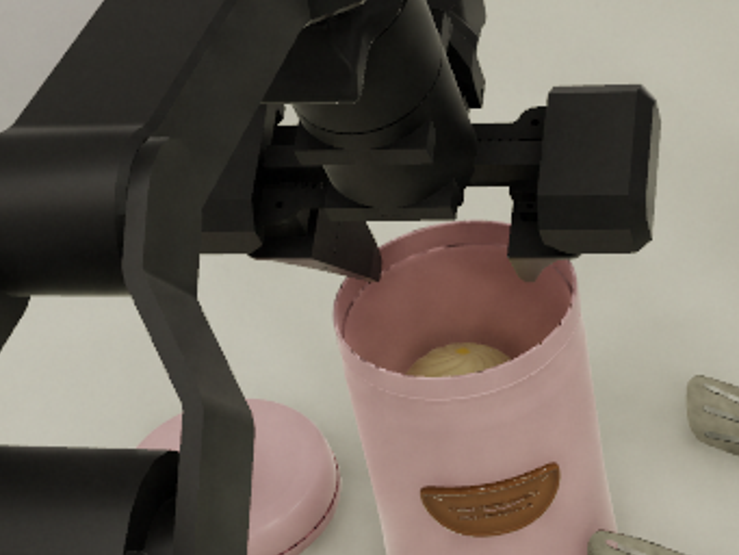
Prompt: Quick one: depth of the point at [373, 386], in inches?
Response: 32.7

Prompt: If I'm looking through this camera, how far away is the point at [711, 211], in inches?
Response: 43.8

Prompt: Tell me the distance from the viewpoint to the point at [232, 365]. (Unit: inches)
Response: 42.7

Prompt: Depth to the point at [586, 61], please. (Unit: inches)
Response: 49.2

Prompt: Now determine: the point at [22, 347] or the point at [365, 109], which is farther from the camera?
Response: point at [22, 347]

